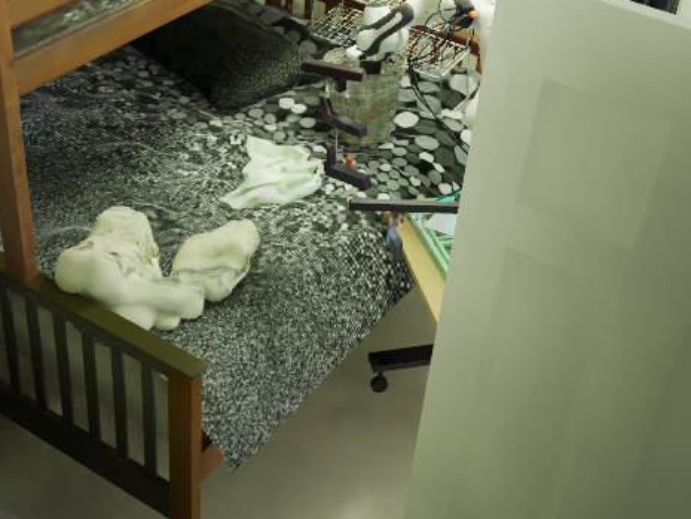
Question: How far does the white towel seen at [277, 173] lie from the point of view of this shot?
Answer: 3.35 meters

Question: Checking: how far is the white towel seen at [277, 173] from the point at [43, 330]?
Answer: 0.86 meters

Question: What depth would a depth sensor at the camera report for the point at [43, 330]?
Answer: 2.97 meters

